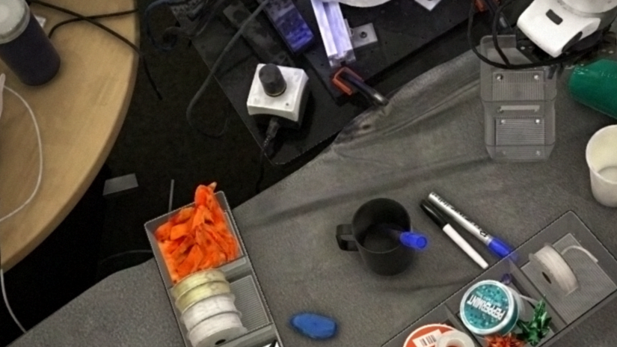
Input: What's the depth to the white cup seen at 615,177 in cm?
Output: 173 centimeters
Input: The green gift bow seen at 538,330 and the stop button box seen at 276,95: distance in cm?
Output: 52 centimeters
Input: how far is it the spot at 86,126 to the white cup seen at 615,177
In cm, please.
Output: 83 centimeters
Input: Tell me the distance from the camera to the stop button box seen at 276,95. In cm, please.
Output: 181 centimeters
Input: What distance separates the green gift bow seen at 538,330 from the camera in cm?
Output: 163 centimeters
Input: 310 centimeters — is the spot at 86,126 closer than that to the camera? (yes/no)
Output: yes
